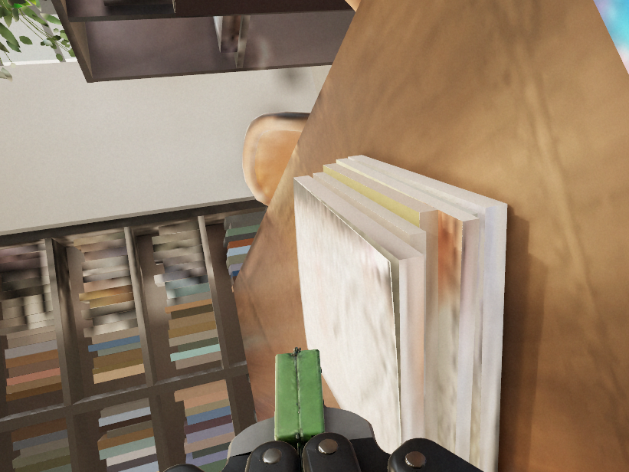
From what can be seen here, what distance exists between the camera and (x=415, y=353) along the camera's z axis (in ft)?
1.04

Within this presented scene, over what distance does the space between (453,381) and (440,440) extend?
0.07 m

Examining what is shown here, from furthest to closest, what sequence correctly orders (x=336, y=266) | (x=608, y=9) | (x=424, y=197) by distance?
1. (x=336, y=266)
2. (x=424, y=197)
3. (x=608, y=9)

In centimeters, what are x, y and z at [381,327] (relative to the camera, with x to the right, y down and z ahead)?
(4.4, 6.0, 32.8)

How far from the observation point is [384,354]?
0.33 meters

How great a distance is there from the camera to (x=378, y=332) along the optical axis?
336 millimetres

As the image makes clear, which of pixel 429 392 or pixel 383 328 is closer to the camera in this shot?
pixel 383 328

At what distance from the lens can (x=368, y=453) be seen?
116 millimetres

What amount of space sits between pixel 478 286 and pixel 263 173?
33.55 inches

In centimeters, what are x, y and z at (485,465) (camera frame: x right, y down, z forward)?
(12.7, 17.0, 36.9)

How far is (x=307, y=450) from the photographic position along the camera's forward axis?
11.3 cm

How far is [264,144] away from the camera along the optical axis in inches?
40.01

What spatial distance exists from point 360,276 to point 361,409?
0.425ft

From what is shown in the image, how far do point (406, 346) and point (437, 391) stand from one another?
3.03 inches

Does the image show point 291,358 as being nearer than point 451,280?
Yes

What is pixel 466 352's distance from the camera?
329mm

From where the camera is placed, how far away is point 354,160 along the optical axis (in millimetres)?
510

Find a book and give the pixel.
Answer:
(457,319)
